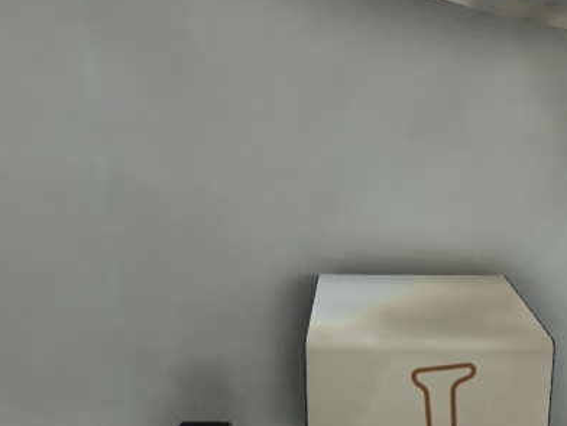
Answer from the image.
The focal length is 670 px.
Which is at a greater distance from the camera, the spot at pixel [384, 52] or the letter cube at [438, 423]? Of the spot at pixel [384, 52] and the letter cube at [438, 423], the one with the larger depth is the spot at pixel [384, 52].
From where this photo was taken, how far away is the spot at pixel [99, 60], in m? The distance from the camera to the spot at pixel [99, 60] is 0.108 m.
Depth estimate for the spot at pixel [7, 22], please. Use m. Looking through the camera, the spot at pixel [7, 22] is about 0.109 m away.
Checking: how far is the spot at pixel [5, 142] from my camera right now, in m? Looking through the camera, the spot at pixel [5, 142] is about 0.112 m away.
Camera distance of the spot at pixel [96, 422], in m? From where the picture was taken, the spot at pixel [96, 422] is about 0.120 m away.
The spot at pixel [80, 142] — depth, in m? Looking through the camera, the spot at pixel [80, 142] is about 0.111 m away.
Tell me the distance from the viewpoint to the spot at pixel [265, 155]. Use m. In camera coordinates, the spot at pixel [265, 155] has a depth of 0.107 m.
